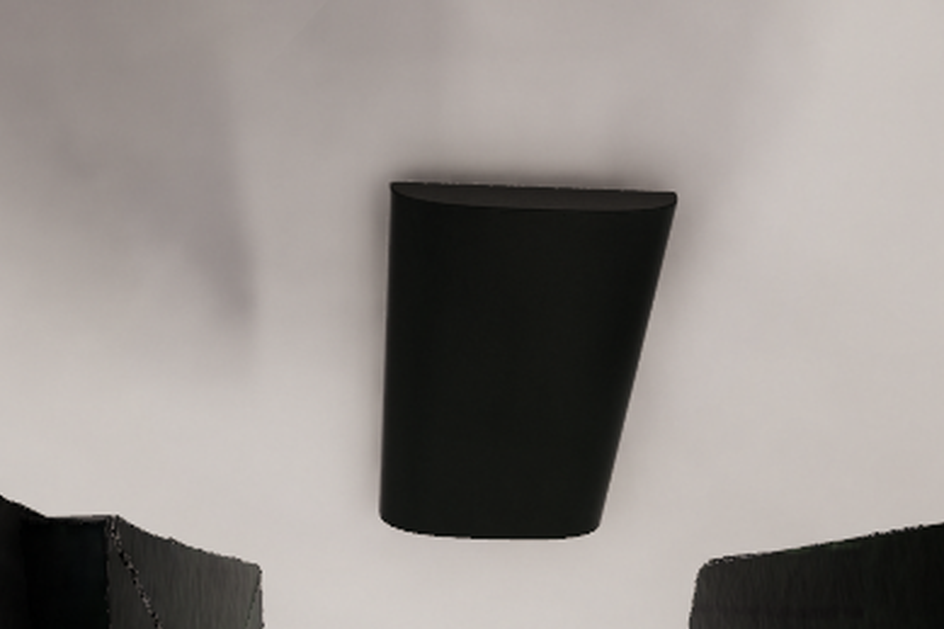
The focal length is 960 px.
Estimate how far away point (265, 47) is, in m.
0.122
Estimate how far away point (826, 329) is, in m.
0.149
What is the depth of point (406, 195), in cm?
13.0
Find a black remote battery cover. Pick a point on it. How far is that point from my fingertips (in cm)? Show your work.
Where the fingertips would meet: pixel (482, 550), depth: about 10.8 cm
Black remote battery cover: pixel (486, 338), depth: about 14.1 cm
Forward = object depth - fingertip depth = 14.1 - 10.8 = 3.3 cm
Right of the fingertips: about 0.3 cm
Down from the fingertips: about -2.7 cm
Total distance = sqrt(forward^2 + right^2 + down^2) = sqrt(3.3^2 + 0.3^2 + (-2.7)^2) = 4.3 cm
